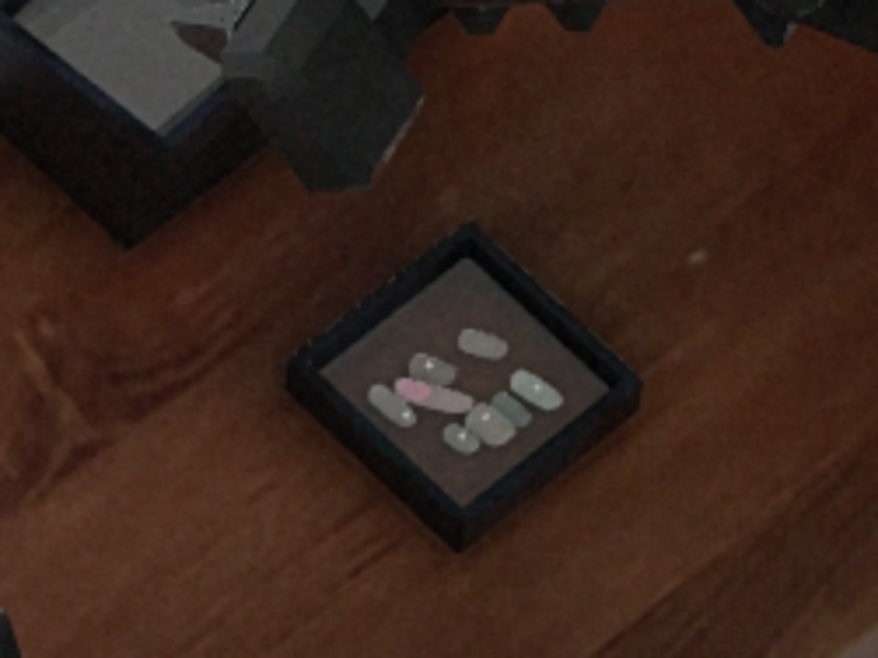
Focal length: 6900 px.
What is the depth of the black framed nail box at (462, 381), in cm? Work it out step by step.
Physical span ~ 9.1 cm
Opposite edges: (374, 294), (556, 475)
Span in the image = sqrt((556 - 374)**2 + (475 - 294)**2) = 257 px
Distance = focal length * physical span / span in the image = 6900 * 9.1 / 257 = 244.3 cm
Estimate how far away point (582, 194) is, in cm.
248.4
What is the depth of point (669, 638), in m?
2.381
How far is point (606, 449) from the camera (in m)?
2.423
